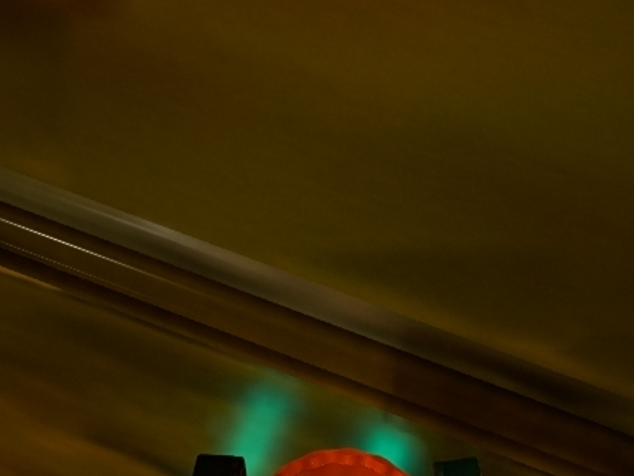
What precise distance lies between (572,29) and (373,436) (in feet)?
0.30

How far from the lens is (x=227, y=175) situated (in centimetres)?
16.2

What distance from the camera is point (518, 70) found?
0.517 feet

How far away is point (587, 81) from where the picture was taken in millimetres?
156

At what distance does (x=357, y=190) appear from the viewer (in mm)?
160

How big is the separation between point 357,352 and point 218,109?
57mm

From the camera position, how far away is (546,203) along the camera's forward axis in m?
0.15

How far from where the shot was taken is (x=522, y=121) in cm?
15.7

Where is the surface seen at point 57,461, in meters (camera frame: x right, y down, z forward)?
(-0.071, 0.061, 0.220)

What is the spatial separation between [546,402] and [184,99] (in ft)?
0.31

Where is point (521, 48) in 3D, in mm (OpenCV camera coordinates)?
(41, -38, 158)

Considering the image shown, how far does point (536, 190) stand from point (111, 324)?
3.66 inches

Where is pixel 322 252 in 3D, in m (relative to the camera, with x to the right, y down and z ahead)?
(0.001, 0.003, 0.159)

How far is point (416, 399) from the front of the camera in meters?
0.16

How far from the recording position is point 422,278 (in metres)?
0.16

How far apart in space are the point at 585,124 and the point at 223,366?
0.293ft

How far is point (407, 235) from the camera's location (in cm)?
15.8
